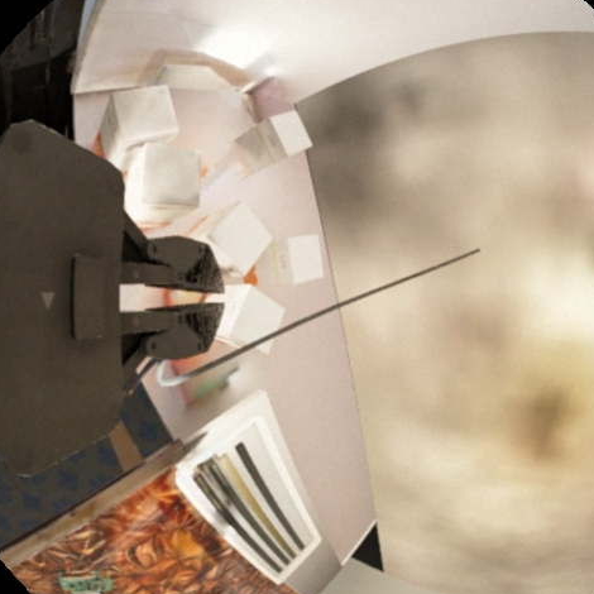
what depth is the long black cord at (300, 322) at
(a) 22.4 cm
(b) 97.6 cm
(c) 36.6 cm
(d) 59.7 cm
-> (a)
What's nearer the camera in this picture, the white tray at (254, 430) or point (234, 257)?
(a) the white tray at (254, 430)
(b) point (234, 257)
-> (b)
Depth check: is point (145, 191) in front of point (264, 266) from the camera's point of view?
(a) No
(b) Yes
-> (b)
